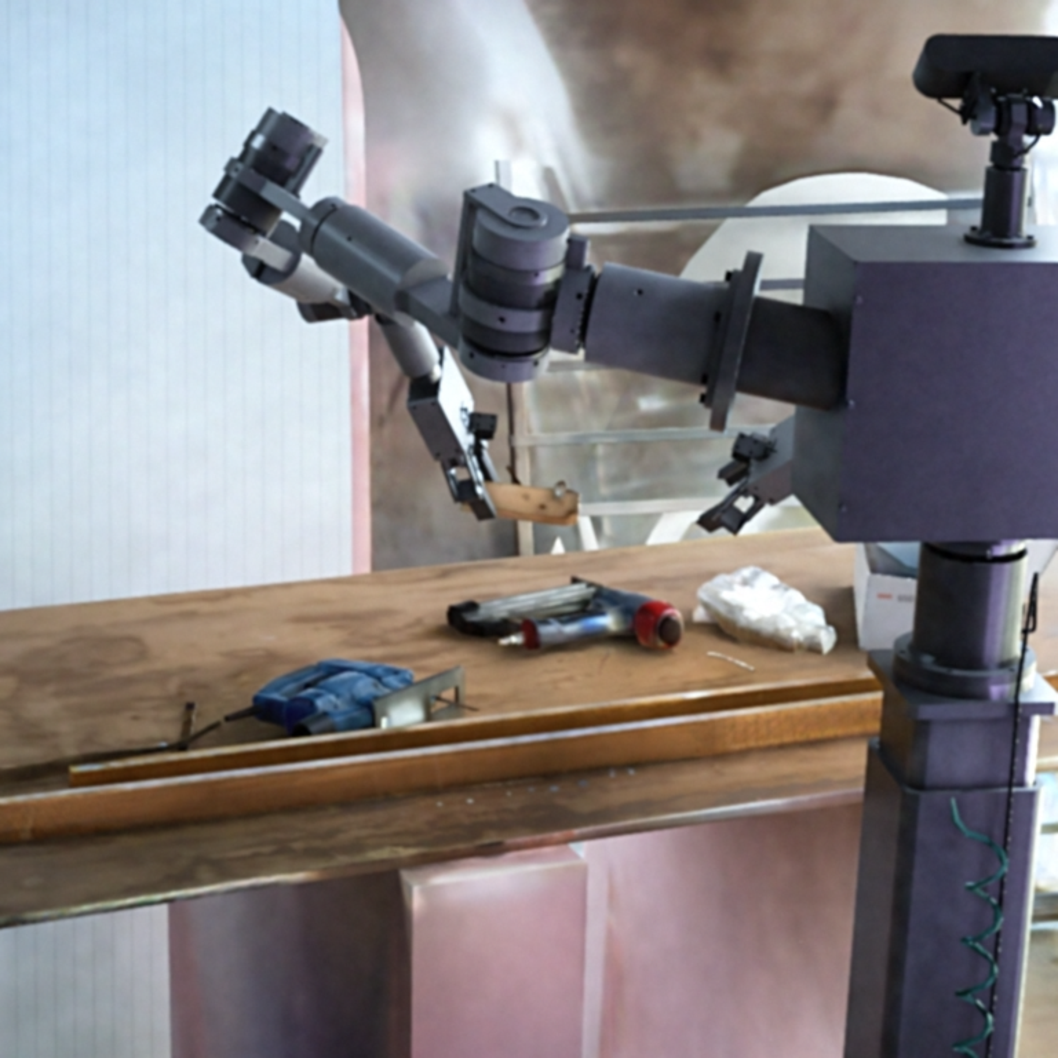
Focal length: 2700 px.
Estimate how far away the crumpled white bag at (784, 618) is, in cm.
347.4
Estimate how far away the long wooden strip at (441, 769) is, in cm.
295.1
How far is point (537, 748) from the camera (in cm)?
291.9
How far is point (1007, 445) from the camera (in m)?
2.424
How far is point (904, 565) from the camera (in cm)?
357.7
